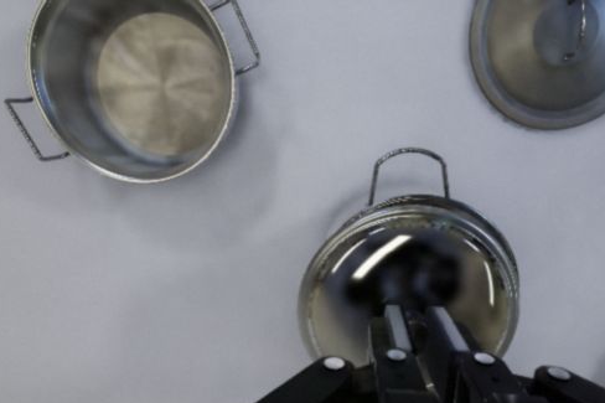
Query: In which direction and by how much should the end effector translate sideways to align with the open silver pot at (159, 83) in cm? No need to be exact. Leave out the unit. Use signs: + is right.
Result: -13
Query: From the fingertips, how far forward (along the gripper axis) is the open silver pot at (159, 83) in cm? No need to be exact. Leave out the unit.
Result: 10
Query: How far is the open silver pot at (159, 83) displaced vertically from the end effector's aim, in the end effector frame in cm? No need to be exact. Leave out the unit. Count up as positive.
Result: +10
